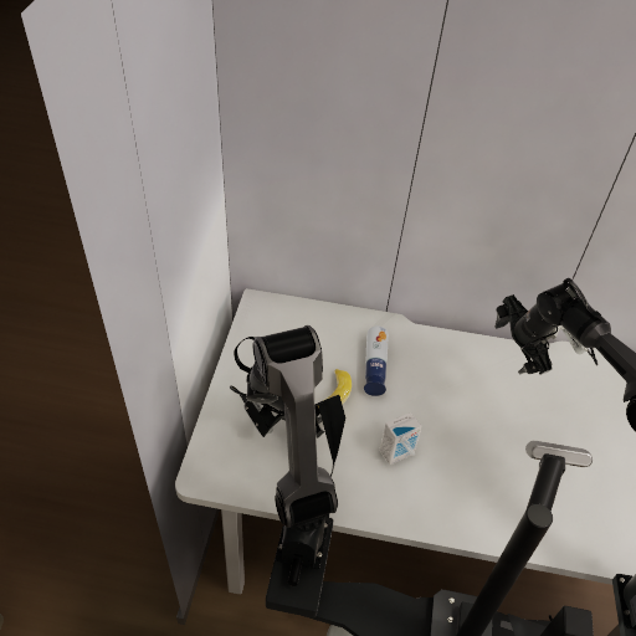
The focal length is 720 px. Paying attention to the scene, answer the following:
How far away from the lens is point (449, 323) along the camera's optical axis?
180.3cm

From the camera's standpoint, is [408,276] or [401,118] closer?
[401,118]

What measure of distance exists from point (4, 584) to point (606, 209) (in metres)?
1.857

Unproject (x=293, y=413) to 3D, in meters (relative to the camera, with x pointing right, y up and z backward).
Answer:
(-0.037, -0.147, -1.116)

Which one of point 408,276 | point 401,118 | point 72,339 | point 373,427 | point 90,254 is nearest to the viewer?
point 90,254

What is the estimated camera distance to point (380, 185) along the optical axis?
152.9 centimetres

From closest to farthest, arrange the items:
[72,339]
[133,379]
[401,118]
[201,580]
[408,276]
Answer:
[133,379] < [401,118] < [408,276] < [201,580] < [72,339]

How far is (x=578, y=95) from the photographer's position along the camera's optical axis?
130.3cm

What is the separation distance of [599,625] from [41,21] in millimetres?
2076

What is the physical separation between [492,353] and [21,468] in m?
1.519

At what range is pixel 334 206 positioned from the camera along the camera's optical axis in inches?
62.72

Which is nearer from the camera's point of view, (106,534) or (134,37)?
(134,37)

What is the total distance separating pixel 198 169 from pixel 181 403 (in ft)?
1.649

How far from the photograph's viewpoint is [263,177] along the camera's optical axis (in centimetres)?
156.5

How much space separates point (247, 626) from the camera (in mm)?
2004

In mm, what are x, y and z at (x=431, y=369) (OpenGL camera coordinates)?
(266, -121, -1694)

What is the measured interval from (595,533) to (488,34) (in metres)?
0.970

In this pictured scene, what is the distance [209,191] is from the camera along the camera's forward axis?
1489 mm

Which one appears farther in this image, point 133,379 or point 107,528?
point 107,528

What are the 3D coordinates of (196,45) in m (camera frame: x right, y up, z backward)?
(-0.209, 0.470, -1.248)

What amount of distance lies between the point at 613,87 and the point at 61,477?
6.224ft

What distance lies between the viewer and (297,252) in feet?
5.630

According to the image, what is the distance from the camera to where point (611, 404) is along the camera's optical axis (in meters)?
1.655
